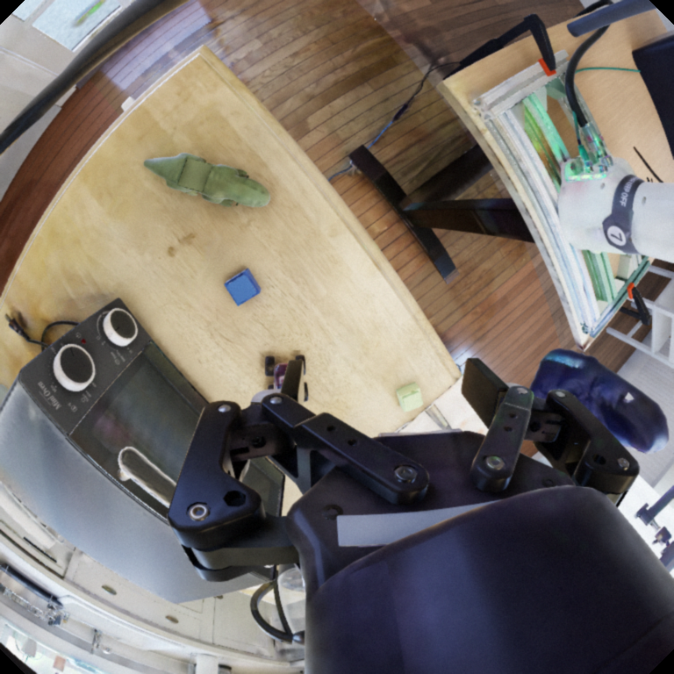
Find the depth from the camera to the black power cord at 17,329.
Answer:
Estimated at 31.3 centimeters.
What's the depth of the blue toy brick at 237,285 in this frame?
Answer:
Depth: 34.9 centimeters.
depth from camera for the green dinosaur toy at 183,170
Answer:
It's 26.7 centimeters away.
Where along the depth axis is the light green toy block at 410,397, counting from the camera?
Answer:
44.1 centimeters.
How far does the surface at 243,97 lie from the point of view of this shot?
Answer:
Roughly 29.0 centimeters.
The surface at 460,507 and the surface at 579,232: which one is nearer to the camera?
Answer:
The surface at 460,507 is closer.
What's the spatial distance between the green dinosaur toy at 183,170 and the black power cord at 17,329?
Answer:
They're about 37.7 centimeters apart.
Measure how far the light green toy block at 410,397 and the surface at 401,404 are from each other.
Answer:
Close to 2.0 centimeters.
